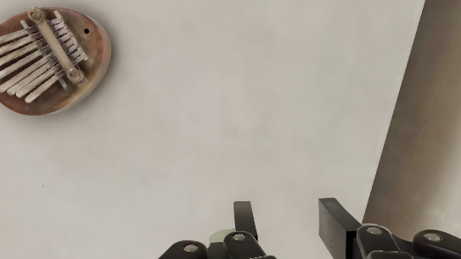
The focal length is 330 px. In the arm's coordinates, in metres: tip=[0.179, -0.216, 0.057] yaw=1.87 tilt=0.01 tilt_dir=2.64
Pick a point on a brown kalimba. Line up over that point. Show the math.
Brown kalimba: pixel (38, 56)
Spot straight below the gripper: (268, 187)
Error right in the image ~ -0.125 m
Error up in the image ~ 0.088 m
Image right, in the arm's axes = (cos(yaw), sin(yaw)) = (cos(1.87), sin(1.87)) = (-0.295, 0.956)
Image up, in the arm's axes = (-sin(yaw), cos(yaw)) = (-0.956, -0.295)
Move = error right * image right + error up * image up = -0.125 * (-0.295, 0.956) + 0.088 * (-0.956, -0.295) = (-0.047, -0.145) m
Goal = tip + move = (0.179, -0.216) + (-0.047, -0.145) = (0.132, -0.361) m
Distance to move = sqrt((-0.047)**2 + (-0.145)**2) = 0.152 m
Lined up to begin with (within 0.02 m)? 0.152 >= 0.02, so no
